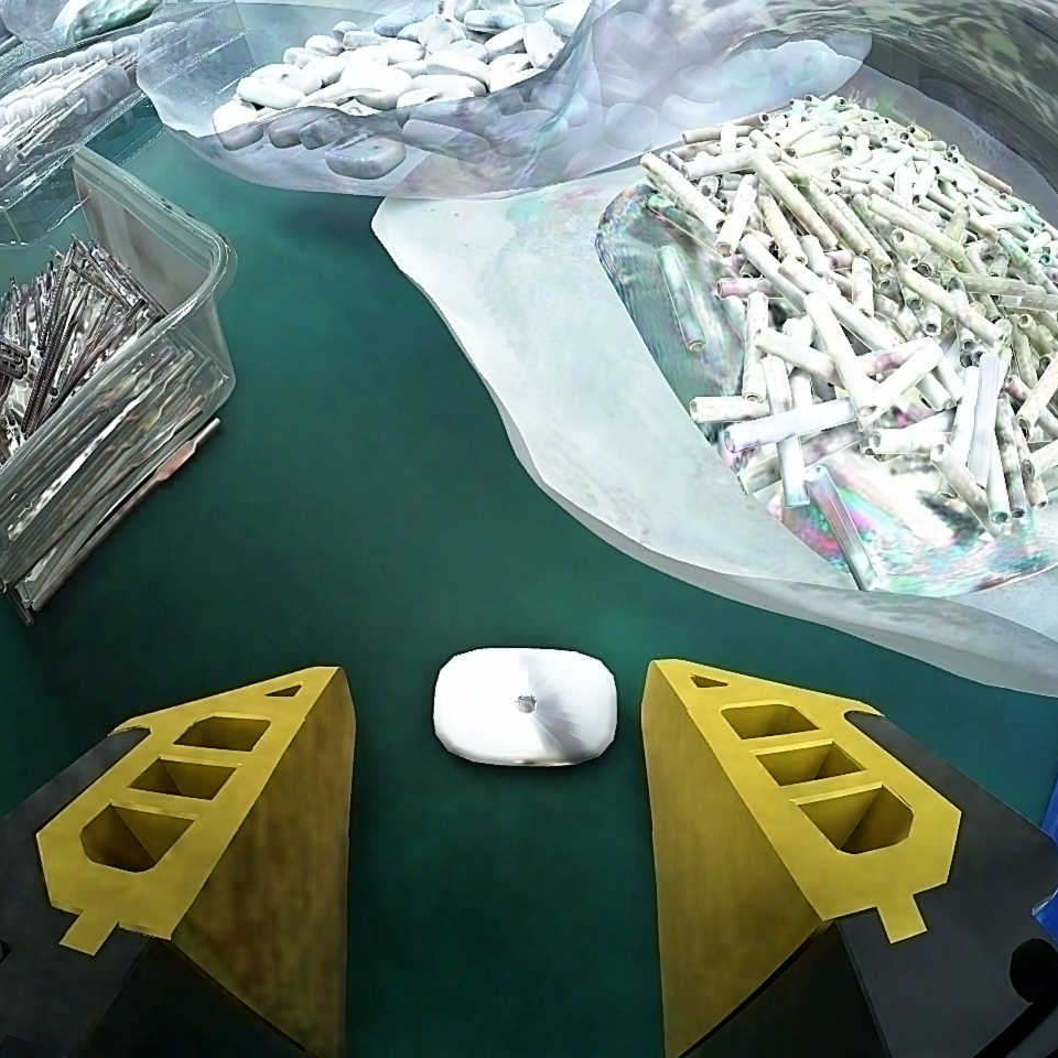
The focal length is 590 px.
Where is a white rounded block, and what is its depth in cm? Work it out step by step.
Location: (497, 708)
Edge pixels: (434, 706), (617, 706)
Span in pixels = 617 - 434 = 183 px
Real span ≈ 3.4 cm
Distance from the camera = focal length × real span / span in pixels = 590 × 3.4 / 183 = 11.0 cm
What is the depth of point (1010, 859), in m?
0.031
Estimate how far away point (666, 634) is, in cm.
12.1
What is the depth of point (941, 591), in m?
0.117
